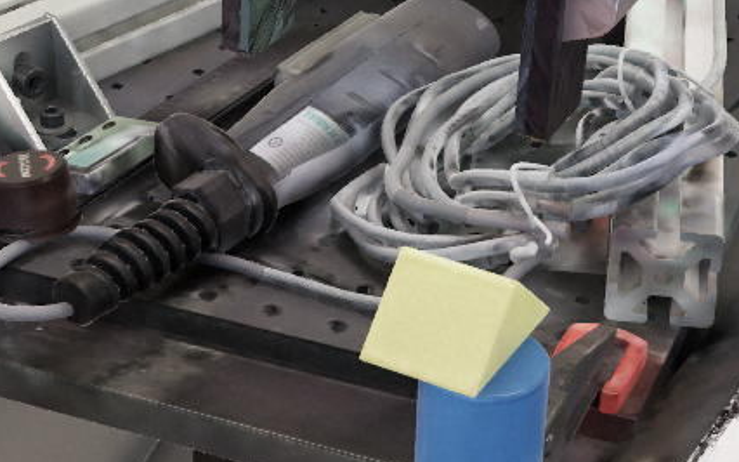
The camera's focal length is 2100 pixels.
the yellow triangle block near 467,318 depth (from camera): 0.466 meters
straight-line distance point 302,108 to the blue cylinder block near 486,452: 0.361 meters
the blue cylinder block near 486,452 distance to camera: 0.470 meters
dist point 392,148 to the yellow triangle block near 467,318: 0.353 meters
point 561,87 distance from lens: 0.433 meters
